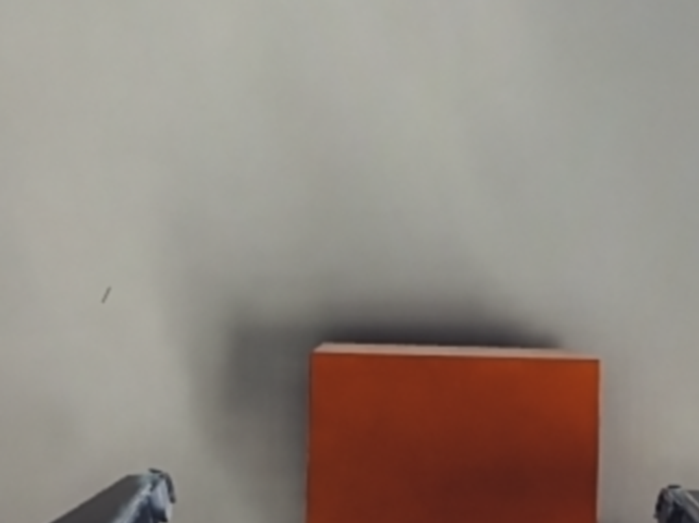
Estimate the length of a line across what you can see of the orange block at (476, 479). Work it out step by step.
True size ≈ 3.2 cm
Endpoints: (307, 475), (598, 483)
Size in pixels = √((598 - 307)² + (483 - 475)²) = 291 px
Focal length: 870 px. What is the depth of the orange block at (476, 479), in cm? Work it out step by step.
Distance from the camera = focal length × true size / size in pixels = 870 × 3.2 / 291 = 9.6 cm
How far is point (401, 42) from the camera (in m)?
0.110
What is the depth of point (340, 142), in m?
0.110
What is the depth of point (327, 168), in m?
0.110
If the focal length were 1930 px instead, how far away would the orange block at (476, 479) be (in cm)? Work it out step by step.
Distance from the camera = focal length × true size / size in pixels = 1930 × 3.2 / 291 = 21.2 cm
